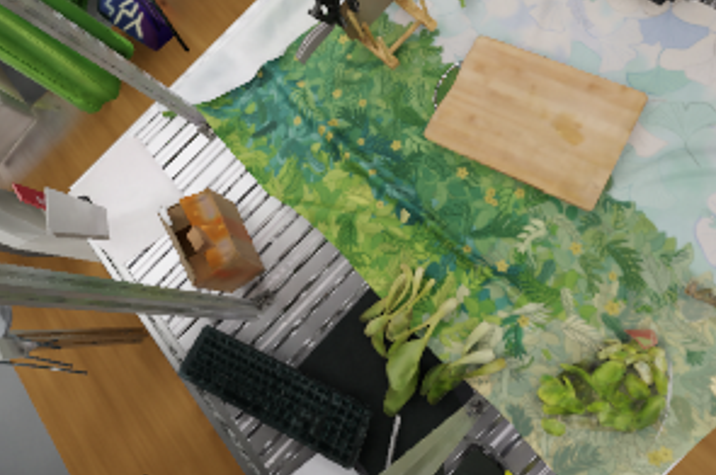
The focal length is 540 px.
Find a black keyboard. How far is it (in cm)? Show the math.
Position in the image: (256, 396)
Edges: (262, 423), (293, 368)
Size in the image = √((293 - 262)² + (423 - 368)²) = 63 px
Real size ≈ 11.0 cm
Depth = focal length × real size / size in the image = 540 × 11.0 / 63 = 94.3 cm
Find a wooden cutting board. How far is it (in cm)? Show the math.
Position in the image: (552, 117)
Edges: (505, 174), (556, 60)
Size in the image = √((556 - 505)² + (174 - 60)²) = 125 px
Real size ≈ 24.1 cm
Depth = focal length × real size / size in the image = 540 × 24.1 / 125 = 104.1 cm
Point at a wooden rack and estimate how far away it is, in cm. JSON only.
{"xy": [408, 3], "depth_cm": 114.5}
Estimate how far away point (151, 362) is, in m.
1.901
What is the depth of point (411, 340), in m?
0.967
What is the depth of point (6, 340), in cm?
126.3
